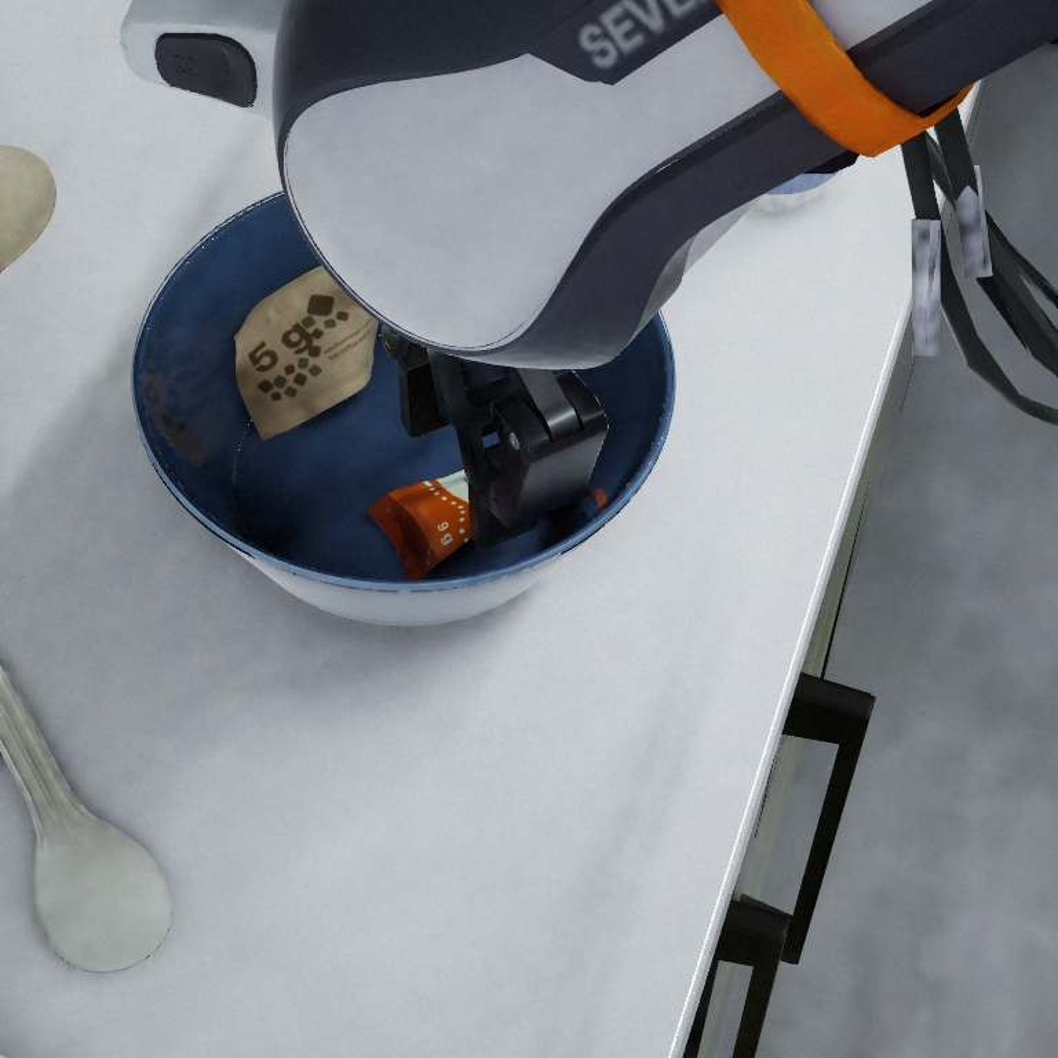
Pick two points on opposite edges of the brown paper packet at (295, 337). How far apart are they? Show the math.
Actual size ≈ 4.4 cm
Endpoints: (271, 293), (333, 404)
Size in the image = √((333 − 271)² + (404 − 293)²) = 127 px
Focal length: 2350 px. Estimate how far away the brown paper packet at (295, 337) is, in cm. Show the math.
Distance from the camera = focal length × actual size ÷ size in the image = 2350 × 4.4 ÷ 127 = 81.4 cm
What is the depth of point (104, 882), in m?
0.71
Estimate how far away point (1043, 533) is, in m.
1.88
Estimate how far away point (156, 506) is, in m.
0.81
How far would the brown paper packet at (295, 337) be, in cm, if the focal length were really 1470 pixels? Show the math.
Distance from the camera = focal length × actual size ÷ size in the image = 1470 × 4.4 ÷ 127 = 50.9 cm
